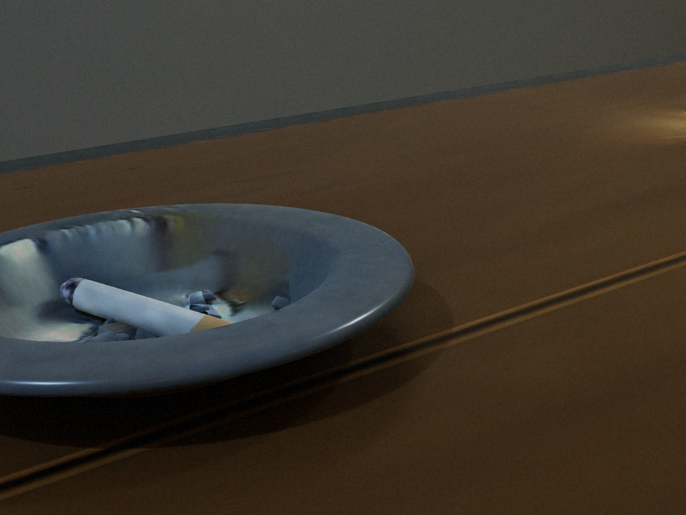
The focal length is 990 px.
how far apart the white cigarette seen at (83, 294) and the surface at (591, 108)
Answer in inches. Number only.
14.1

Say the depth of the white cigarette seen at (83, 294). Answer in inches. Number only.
9.8

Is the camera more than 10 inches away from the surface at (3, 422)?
No.

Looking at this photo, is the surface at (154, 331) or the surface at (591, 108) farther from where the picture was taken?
surface at (591, 108)

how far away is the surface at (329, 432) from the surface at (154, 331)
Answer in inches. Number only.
2.3

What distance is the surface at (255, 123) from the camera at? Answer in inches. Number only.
21.0

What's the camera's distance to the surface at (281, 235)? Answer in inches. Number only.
10.5

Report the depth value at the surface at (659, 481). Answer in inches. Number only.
6.7

